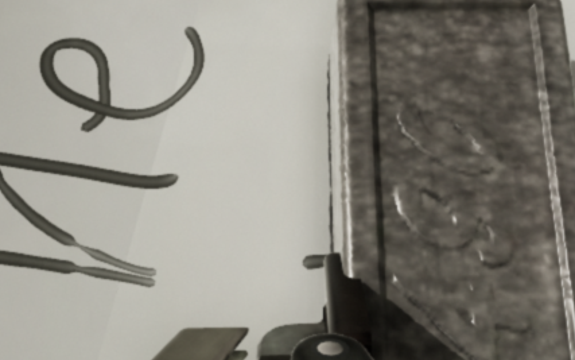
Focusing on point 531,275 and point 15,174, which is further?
point 15,174

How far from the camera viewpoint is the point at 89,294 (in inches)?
7.28

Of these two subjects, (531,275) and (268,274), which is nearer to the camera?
(531,275)

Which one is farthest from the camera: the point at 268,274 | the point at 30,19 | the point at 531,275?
the point at 30,19

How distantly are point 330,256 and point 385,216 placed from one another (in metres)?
0.01

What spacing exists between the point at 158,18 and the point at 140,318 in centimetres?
8.0

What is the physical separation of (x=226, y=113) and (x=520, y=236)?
8.1 centimetres

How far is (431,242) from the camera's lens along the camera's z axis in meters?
0.16

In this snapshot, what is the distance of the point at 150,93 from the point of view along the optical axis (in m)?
0.20

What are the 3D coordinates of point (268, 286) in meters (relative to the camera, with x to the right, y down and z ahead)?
(-0.004, 0.024, 0.184)

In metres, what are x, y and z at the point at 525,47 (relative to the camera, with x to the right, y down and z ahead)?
(0.052, -0.029, 0.172)

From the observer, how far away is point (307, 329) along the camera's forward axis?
13.9cm

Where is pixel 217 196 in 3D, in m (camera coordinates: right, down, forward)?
(-0.017, 0.004, 0.193)

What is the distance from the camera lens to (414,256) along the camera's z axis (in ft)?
0.51

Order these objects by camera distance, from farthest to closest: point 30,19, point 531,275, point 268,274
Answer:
1. point 30,19
2. point 268,274
3. point 531,275

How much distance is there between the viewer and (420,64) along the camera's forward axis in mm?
171

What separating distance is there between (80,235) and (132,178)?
1.8 centimetres

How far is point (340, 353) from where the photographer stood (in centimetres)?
12.1

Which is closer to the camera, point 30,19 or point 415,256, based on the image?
point 415,256

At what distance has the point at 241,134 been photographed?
7.86 inches

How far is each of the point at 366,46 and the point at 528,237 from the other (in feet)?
0.17

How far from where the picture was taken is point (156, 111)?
20.2cm
